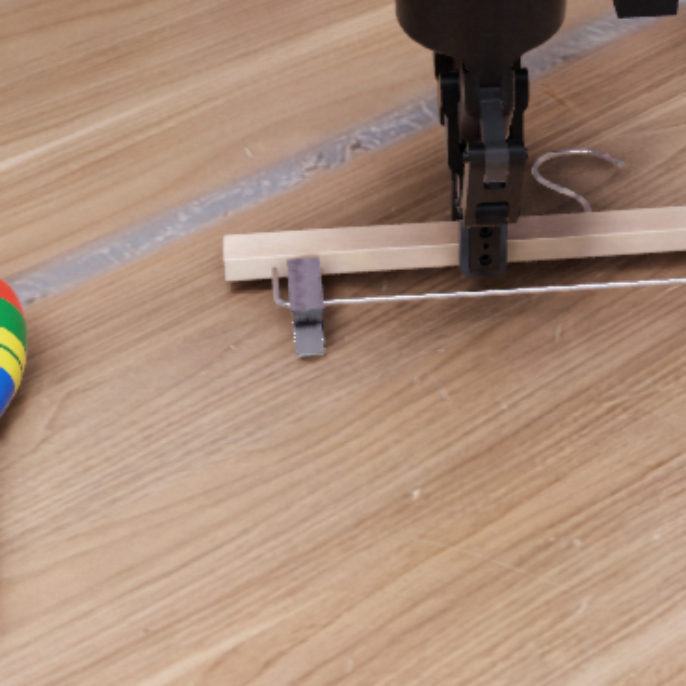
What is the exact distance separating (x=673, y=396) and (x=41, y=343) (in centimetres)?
29.1

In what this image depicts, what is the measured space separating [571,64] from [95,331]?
0.325 m

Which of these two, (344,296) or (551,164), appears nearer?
(344,296)

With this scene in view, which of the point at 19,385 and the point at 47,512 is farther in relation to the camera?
the point at 19,385

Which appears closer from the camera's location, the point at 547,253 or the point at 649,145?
the point at 547,253

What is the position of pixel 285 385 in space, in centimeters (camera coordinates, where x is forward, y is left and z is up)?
(95.4, 2.6, -1.9)

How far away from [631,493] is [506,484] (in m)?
0.053

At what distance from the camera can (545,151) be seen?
1.089m

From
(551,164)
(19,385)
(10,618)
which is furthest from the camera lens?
(551,164)

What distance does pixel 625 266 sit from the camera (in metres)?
1.013

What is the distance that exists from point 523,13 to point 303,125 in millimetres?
242

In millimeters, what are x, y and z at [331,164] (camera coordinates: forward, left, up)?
(1086, 6, 91)

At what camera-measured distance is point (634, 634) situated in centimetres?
83.1

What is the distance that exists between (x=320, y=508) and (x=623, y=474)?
0.131 meters

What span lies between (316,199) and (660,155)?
0.179 meters

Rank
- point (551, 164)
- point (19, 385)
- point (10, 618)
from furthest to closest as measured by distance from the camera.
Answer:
1. point (551, 164)
2. point (19, 385)
3. point (10, 618)

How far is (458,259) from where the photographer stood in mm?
999

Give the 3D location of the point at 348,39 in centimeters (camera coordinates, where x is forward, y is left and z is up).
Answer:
(117.7, -0.3, 16.7)

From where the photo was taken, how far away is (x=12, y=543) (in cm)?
88.2

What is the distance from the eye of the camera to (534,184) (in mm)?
1067

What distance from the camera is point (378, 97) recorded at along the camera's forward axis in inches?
44.57

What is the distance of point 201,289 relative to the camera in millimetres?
1010

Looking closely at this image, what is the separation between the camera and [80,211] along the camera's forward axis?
106.1 centimetres
